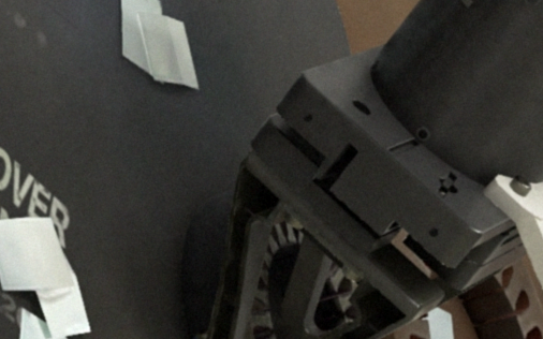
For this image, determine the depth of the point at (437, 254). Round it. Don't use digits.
seventy-nine centimetres
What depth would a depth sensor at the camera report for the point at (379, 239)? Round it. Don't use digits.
eighty centimetres
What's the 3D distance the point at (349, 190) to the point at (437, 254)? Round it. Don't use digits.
three centimetres
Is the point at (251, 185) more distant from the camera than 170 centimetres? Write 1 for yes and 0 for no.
0
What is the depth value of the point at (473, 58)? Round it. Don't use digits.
eighty centimetres
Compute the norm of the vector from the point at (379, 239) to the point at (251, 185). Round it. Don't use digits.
four centimetres
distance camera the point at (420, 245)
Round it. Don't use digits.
eighty-two centimetres
